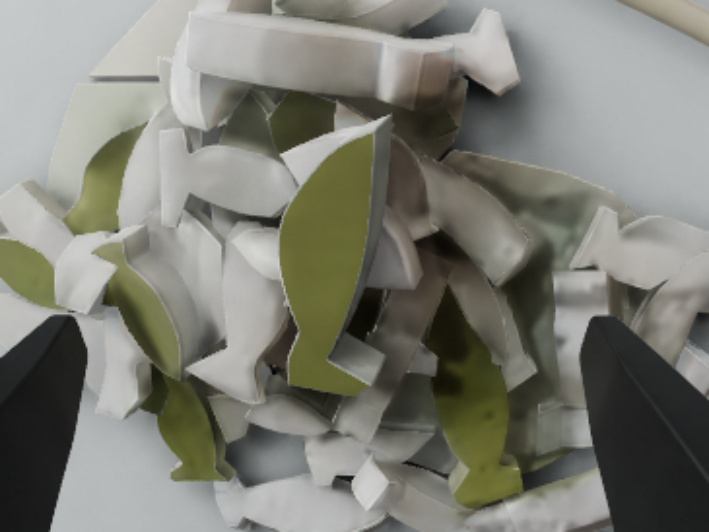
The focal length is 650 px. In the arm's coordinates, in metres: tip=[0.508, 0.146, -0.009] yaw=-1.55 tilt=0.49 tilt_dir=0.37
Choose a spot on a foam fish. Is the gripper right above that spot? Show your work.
Foam fish: pixel (197, 179)
Spot straight below the gripper: (369, 283)
Error right in the picture ≈ -0.044 m
Error up in the picture ≈ 0.023 m
Picture right, in the arm's axes = (cos(yaw), sin(yaw)) = (cos(-1.55), sin(-1.55)) = (0.021, -1.000)
Picture up, in the arm's axes = (-sin(yaw), cos(yaw)) = (1.000, 0.021)
Move = error right × picture right + error up × picture up = -0.044 × (0.021, -1.000) + 0.023 × (1.000, 0.021) = (0.022, 0.044) m
Target = tip + move = (0.508, 0.146) + (0.022, 0.044) = (0.530, 0.190) m
Distance to move = √(0.022² + 0.044²) = 0.049 m
Lined up (within 0.02 m)? 0.049 ≥ 0.02, so no
